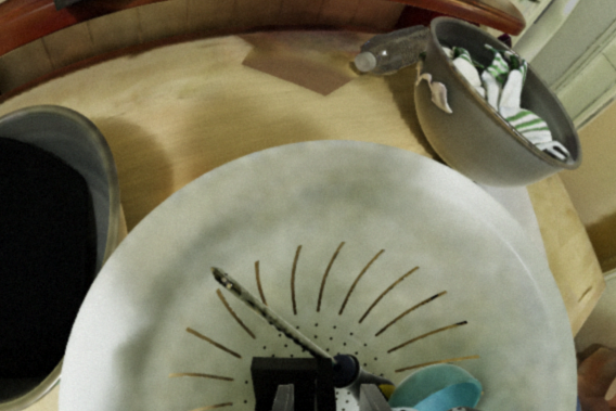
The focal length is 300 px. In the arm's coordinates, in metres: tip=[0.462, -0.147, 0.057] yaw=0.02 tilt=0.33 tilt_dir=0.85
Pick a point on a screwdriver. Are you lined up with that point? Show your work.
Screwdriver: pixel (347, 376)
Spot straight below the gripper: (323, 402)
Offset right in the image ≈ 0.022 m
Offset up in the image ≈ 0.011 m
Image right, in the arm's axes = (cos(yaw), sin(yaw)) = (cos(0.02), sin(0.02)) = (1.000, 0.020)
Image up, in the arm's axes = (-sin(yaw), cos(yaw)) = (-0.020, 1.000)
Move = offset right · image right + offset up · image up = 0.022 · (1.000, 0.020) + 0.011 · (-0.020, 1.000) = (0.022, 0.011) m
Target = tip + move = (0.462, -0.147) + (0.022, 0.011) = (0.484, -0.136) m
Distance to move = √(0.022² + 0.011²) = 0.025 m
Lined up (within 0.02 m)? 0.025 ≥ 0.02, so no
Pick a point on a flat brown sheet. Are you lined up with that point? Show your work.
Flat brown sheet: pixel (297, 61)
Spot straight below the gripper: (323, 402)
Offset right in the image ≈ 0.001 m
Offset up in the image ≈ 0.397 m
Image right, in the arm's axes = (cos(yaw), sin(yaw)) = (cos(0.02), sin(0.02)) = (1.000, 0.020)
Image up, in the arm's axes = (-sin(yaw), cos(yaw)) = (-0.020, 1.000)
Move = offset right · image right + offset up · image up = 0.001 · (1.000, 0.020) + 0.397 · (-0.020, 1.000) = (-0.007, 0.397) m
Target = tip + move = (0.462, -0.147) + (-0.007, 0.397) = (0.455, 0.250) m
Distance to move = √((-0.007)² + 0.397²) = 0.397 m
Lined up (within 0.02 m)? 0.397 ≥ 0.02, so no
